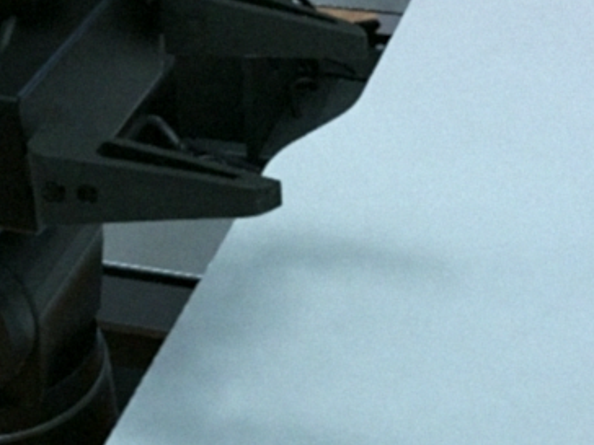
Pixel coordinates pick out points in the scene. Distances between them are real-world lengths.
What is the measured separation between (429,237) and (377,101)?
11.1 centimetres

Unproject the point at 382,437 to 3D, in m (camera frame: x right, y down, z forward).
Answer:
(0.030, 0.074, 0.521)

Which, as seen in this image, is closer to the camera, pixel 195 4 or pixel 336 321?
pixel 195 4

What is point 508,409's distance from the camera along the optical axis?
1.727 feet

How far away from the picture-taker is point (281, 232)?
624 mm

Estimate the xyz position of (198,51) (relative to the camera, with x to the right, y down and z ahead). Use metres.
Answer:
(-0.035, -0.061, 0.533)

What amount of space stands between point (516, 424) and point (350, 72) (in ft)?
1.444

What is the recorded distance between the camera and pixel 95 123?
49.8cm

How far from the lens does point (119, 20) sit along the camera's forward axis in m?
0.504

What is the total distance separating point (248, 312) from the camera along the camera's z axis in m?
0.583

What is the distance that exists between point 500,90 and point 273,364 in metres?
0.211

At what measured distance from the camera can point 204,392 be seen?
0.548 m

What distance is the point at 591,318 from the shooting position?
561 millimetres

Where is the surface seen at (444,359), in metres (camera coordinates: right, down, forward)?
(0.054, 0.050, 0.551)

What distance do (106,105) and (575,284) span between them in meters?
0.198

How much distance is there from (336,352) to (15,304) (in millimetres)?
121

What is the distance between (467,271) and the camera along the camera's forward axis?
59.1 centimetres

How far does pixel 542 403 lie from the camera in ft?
1.730

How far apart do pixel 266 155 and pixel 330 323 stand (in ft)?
0.987
